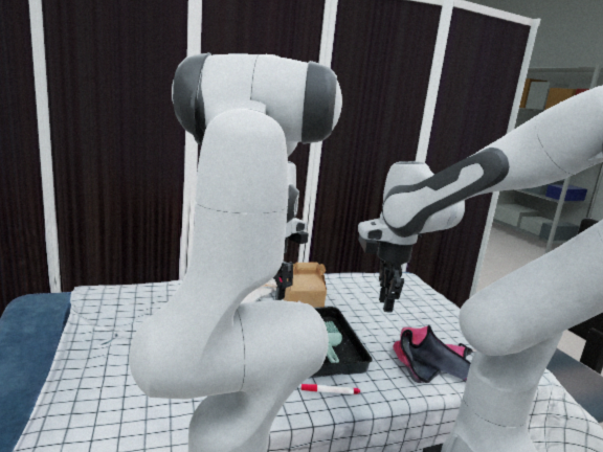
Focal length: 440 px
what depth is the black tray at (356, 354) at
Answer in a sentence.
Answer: From where the picture was taken, the black tray at (356, 354) is about 1.18m away.
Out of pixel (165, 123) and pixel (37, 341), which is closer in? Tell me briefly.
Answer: Depth-wise, of pixel (165, 123) and pixel (37, 341), the nearer is pixel (37, 341).
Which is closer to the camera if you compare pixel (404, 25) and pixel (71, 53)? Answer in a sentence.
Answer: In this photo, of pixel (404, 25) and pixel (71, 53), the one closer to the camera is pixel (71, 53).
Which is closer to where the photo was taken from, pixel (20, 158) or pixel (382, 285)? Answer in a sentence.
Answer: Pixel (20, 158) and pixel (382, 285) differ in depth, and the closer of them is pixel (382, 285).
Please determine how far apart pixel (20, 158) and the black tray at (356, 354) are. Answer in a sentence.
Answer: The actual distance between pixel (20, 158) and the black tray at (356, 354) is close to 1.27m.
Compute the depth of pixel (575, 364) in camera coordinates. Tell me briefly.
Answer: In this image, the depth of pixel (575, 364) is roughly 1.69m.
